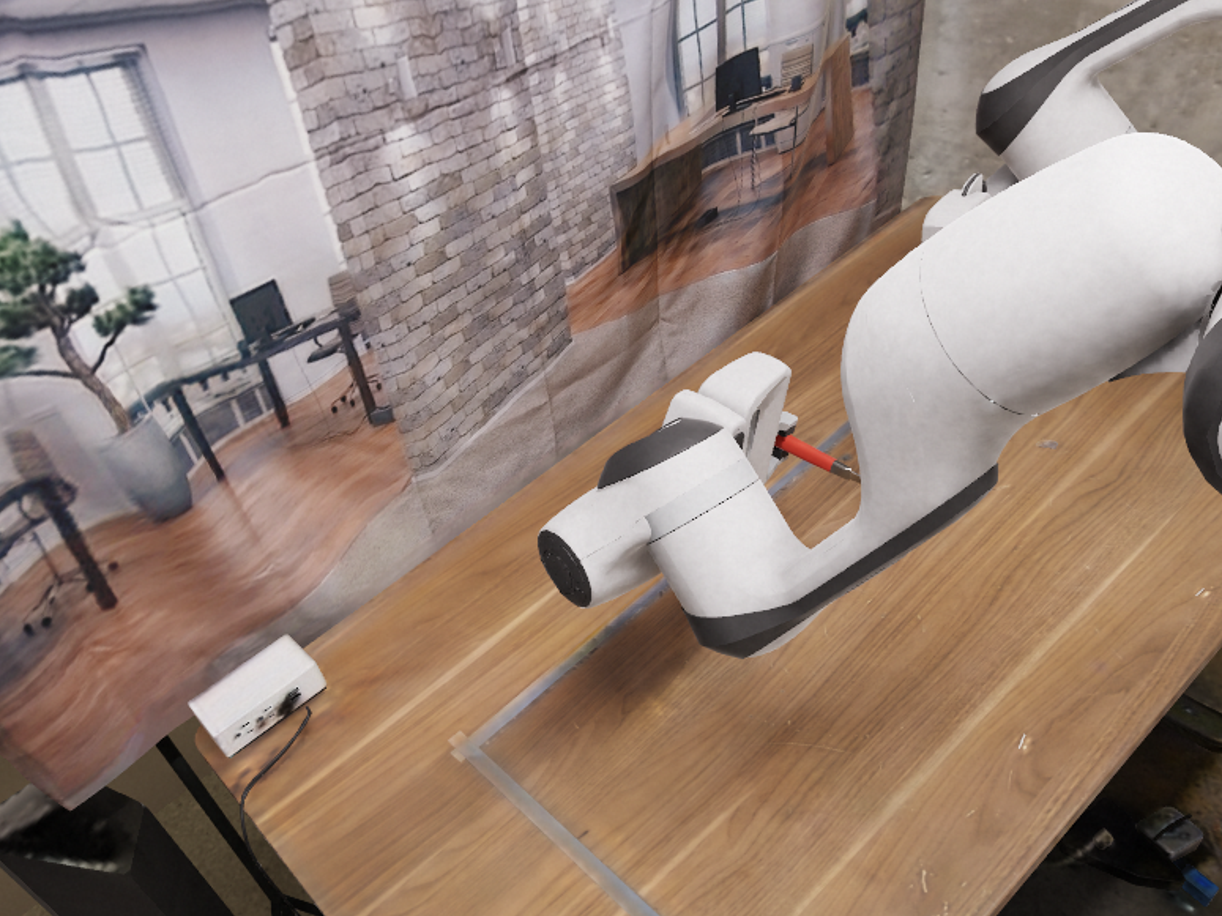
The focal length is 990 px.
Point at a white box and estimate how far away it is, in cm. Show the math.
Position in the image: (249, 711)
Edge pixels: (206, 731), (311, 657)
Size in pixels = sqrt((311 - 206)**2 + (731 - 657)**2) = 128 px
Physical size ~ 14.1 cm
Depth = focal length * physical size / size in pixels = 990 * 14.1 / 128 = 109.1 cm
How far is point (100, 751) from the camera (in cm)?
114.8
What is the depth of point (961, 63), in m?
1.53
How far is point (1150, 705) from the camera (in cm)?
93.2
